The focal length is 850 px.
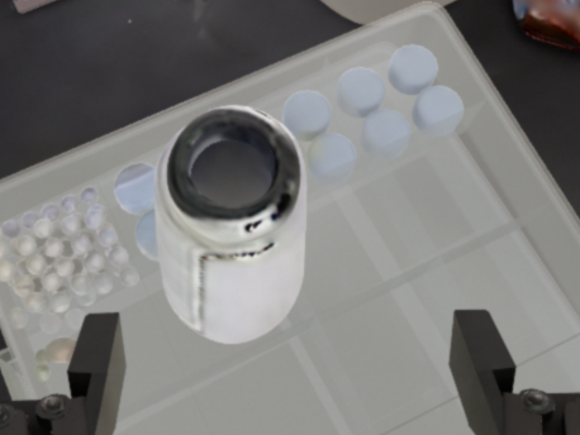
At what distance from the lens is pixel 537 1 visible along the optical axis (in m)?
0.458

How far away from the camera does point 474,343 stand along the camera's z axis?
17.6 cm

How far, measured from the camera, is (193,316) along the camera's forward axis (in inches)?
11.07

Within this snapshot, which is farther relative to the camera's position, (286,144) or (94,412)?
(286,144)

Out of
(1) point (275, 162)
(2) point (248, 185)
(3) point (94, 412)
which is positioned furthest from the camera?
(2) point (248, 185)

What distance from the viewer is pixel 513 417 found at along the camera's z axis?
15.7cm

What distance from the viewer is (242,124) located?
0.222 m

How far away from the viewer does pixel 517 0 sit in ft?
1.516

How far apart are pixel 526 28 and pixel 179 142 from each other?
295 millimetres

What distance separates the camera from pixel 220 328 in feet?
0.935

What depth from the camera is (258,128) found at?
0.725 feet

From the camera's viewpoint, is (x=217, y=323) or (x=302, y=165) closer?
(x=302, y=165)

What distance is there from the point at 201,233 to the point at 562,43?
0.306 m

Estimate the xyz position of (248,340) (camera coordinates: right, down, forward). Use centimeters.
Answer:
(-1.5, 4.4, 30.4)

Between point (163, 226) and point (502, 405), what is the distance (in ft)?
0.341

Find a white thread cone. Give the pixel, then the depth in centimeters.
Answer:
(234, 267), 23.1 centimeters

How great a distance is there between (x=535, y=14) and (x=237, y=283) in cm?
28.8

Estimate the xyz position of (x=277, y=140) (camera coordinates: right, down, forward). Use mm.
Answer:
(-3, -20, 220)
